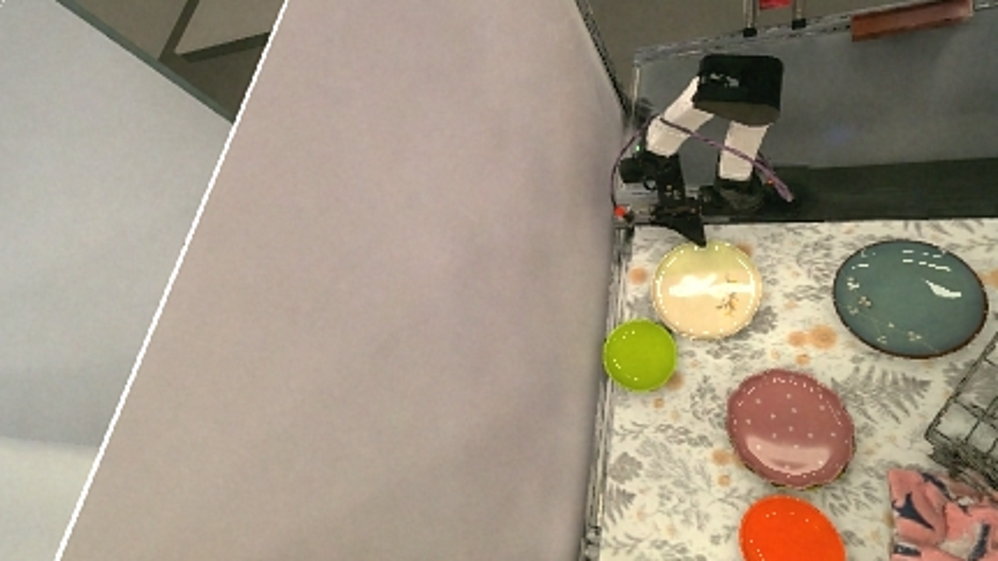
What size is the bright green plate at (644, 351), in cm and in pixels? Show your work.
True size: about 14.9 cm
Edges: (602, 355), (675, 355)
Apparent size = 675 - 602 = 73 px
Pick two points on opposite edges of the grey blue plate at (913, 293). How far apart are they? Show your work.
True size: about 21.1 cm
Edges: (908, 239), (908, 356)
Apparent size = 356 - 239 = 117 px
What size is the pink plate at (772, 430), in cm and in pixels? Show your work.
True size: about 19.1 cm
Edges: (754, 470), (825, 387)
Apparent size = sqrt((825 - 754)^2 + (470 - 387)^2) = 109 px
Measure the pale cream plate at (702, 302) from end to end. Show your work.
True size: about 18.9 cm
Edges: (706, 248), (706, 337)
Apparent size = 337 - 248 = 89 px
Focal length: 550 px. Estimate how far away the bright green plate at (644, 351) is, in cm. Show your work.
Depth = focal length * true size / apparent size = 550 * 14.9 / 73 = 112.3 cm
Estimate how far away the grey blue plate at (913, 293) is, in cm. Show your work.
Depth = focal length * true size / apparent size = 550 * 21.1 / 117 = 99.2 cm
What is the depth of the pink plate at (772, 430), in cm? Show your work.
Depth = focal length * true size / apparent size = 550 * 19.1 / 109 = 96.4 cm
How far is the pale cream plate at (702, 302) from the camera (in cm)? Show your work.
Depth = focal length * true size / apparent size = 550 * 18.9 / 89 = 116.8 cm
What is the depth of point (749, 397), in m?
1.01
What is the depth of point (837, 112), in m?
1.18
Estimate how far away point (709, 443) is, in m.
1.03
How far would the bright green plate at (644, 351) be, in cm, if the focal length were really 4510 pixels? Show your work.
Depth = focal length * true size / apparent size = 4510 * 14.9 / 73 = 920.5 cm
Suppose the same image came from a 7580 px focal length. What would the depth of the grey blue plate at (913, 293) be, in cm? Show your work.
Depth = focal length * true size / apparent size = 7580 * 21.1 / 117 = 1367.0 cm
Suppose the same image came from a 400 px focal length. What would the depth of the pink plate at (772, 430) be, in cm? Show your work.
Depth = focal length * true size / apparent size = 400 * 19.1 / 109 = 70.1 cm
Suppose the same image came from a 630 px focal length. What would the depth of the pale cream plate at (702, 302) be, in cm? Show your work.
Depth = focal length * true size / apparent size = 630 * 18.9 / 89 = 133.8 cm
